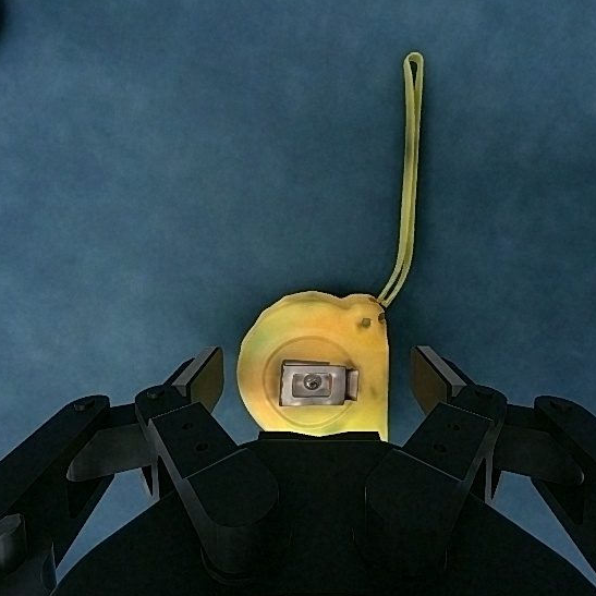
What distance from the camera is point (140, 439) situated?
9.8 cm

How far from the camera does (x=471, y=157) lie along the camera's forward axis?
14.1cm

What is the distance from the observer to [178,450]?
70 millimetres

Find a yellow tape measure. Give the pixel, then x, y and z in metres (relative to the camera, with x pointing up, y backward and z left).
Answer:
(342, 385), at (-0.033, -0.131, -0.018)

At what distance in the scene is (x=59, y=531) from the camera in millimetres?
80

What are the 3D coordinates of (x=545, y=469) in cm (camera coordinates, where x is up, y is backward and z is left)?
(-4.5, -9.1, -6.8)

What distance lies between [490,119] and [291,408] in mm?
164

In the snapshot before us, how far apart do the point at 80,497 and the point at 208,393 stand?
0.046 meters

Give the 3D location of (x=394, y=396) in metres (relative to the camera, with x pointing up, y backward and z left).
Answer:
(-0.049, -0.173, -0.052)

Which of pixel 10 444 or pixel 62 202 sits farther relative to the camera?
pixel 10 444

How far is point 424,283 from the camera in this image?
157mm

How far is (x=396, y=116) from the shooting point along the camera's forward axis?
13.8 centimetres

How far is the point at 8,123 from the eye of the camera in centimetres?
14.7

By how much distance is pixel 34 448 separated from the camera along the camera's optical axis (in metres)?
0.080

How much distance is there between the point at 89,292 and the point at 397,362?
16.7cm

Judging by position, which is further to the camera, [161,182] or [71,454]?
[161,182]

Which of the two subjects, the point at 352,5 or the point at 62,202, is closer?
the point at 352,5

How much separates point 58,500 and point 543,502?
0.740 feet
